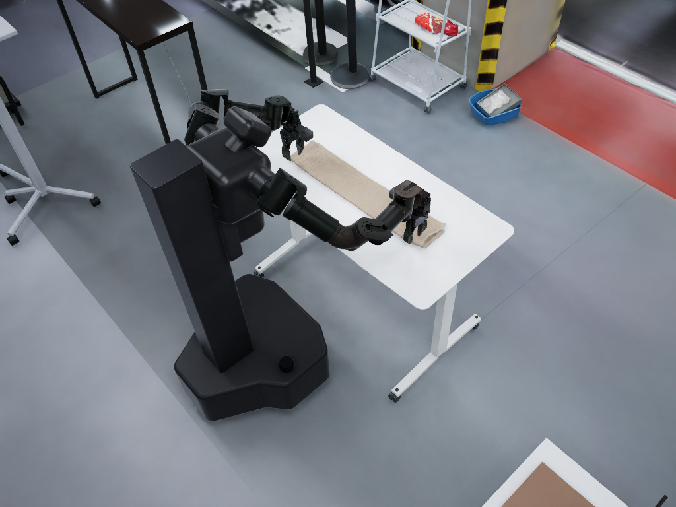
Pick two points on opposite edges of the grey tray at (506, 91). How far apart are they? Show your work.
Physical size ~ 23.5 cm
Edge pixels: (483, 112), (514, 92)
Apparent size = sqrt((514 - 483)**2 + (112 - 92)**2) = 37 px
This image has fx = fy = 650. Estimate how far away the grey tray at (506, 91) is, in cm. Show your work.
Distance from the camera = focal length * physical size / apparent size = 650 * 23.5 / 37 = 412.8 cm
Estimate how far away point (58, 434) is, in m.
2.987
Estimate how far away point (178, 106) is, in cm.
454.3
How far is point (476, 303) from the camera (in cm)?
337.3
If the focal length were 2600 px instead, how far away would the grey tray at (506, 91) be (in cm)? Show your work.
Distance from the camera = focal length * physical size / apparent size = 2600 * 23.5 / 37 = 1651.4 cm
